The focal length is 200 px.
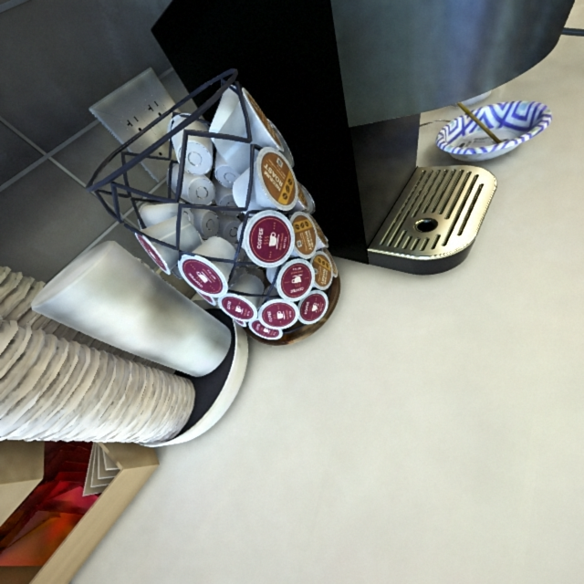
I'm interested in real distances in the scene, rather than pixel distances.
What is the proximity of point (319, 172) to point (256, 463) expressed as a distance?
36.8 centimetres

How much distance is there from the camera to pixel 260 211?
0.177 metres

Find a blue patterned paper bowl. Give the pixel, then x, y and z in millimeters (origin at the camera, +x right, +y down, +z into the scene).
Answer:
(511, 119), at (404, -317, 374)

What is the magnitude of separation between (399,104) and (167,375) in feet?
1.317

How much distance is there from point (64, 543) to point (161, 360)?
225 mm

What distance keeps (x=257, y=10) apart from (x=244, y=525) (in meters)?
0.485

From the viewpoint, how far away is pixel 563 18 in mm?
120

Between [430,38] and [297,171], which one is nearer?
[430,38]

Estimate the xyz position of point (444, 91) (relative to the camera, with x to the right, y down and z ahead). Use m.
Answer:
(0.105, -0.137, 0.139)

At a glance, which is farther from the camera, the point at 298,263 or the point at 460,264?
the point at 460,264

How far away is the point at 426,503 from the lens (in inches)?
7.30

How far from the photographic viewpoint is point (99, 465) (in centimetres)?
26.0

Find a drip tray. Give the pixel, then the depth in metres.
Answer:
(432, 194), 0.320 metres

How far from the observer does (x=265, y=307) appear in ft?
0.795

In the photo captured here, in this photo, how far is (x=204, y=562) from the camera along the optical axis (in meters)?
0.223

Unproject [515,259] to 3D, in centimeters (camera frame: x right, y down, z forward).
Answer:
(29.0, -4.2, 26.4)

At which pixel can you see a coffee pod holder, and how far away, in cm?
[162, 226], 18.6 cm

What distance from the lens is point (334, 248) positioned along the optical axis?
36.3cm

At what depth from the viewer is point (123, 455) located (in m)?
0.275

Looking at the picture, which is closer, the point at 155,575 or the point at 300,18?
the point at 300,18
